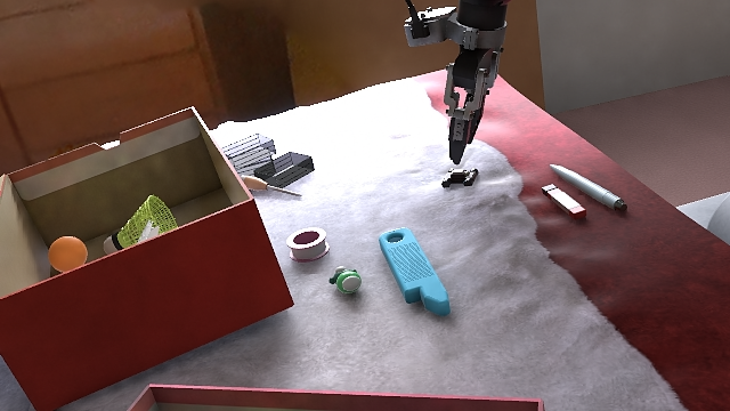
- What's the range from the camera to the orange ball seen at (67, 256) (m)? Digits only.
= 0.8
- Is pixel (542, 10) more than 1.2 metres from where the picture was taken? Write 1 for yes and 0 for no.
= 1
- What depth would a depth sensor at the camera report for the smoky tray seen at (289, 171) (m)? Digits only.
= 1.0
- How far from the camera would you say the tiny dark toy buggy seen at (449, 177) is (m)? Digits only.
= 0.9
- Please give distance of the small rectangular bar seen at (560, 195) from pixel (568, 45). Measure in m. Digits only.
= 1.6
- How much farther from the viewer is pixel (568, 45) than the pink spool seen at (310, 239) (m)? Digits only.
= 1.5
